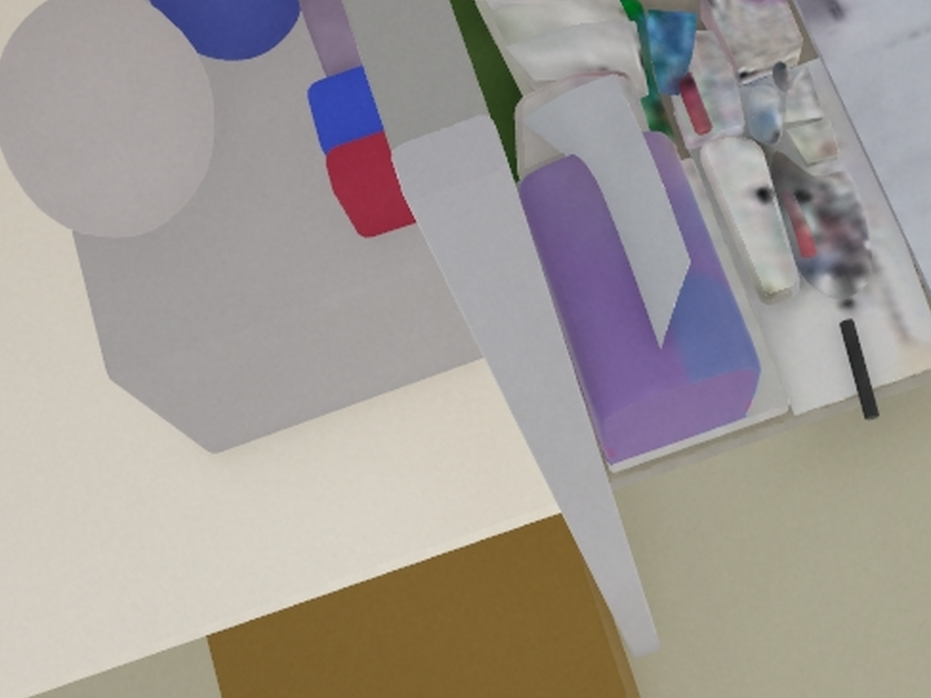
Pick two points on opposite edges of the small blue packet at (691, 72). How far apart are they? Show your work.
Physical span ≈ 4.9 cm
Edge pixels: (658, 83), (728, 62)
Span in the image = √((728 − 658)² + (83 − 62)²) = 73 px
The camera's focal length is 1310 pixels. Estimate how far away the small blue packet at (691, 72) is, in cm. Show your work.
Depth = focal length × physical span ÷ span in the image = 1310 × 4.9 ÷ 73 = 87.9 cm
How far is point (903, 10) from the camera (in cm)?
86.2
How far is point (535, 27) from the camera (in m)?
0.80
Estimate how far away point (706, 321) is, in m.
0.71
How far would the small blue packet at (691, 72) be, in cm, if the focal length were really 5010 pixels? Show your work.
Depth = focal length × physical span ÷ span in the image = 5010 × 4.9 ÷ 73 = 336.3 cm
